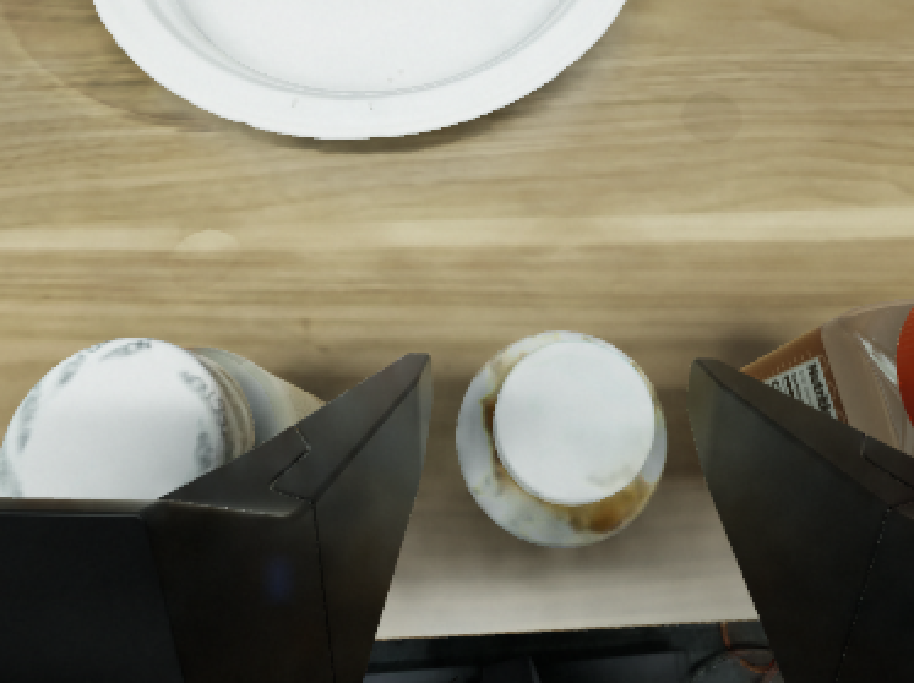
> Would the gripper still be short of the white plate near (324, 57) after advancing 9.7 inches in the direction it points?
no
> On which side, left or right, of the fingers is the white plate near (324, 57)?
To reach the white plate near (324, 57), the hand has to go left.
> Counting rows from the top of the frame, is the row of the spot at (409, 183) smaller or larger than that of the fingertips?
The row number is smaller for the spot at (409, 183).
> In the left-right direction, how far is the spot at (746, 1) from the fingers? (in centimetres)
The left/right displacement of the spot at (746, 1) relative to the tool tip is 8.6 centimetres right.
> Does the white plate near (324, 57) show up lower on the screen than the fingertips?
No.
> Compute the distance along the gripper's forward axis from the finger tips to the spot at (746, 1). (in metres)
The forward distance from the fingertips along the gripper's axis to the spot at (746, 1) is 0.176 metres.
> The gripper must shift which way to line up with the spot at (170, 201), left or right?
With respect to the fingers, the spot at (170, 201) is located on the left.
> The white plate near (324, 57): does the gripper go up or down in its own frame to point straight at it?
For pointing at the white plate near (324, 57), the required vertical shift in gripper coordinates is up.
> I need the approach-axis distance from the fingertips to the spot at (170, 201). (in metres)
In the pointing direction, the distance still to close between the jaws and the spot at (170, 201) is 0.113 metres.
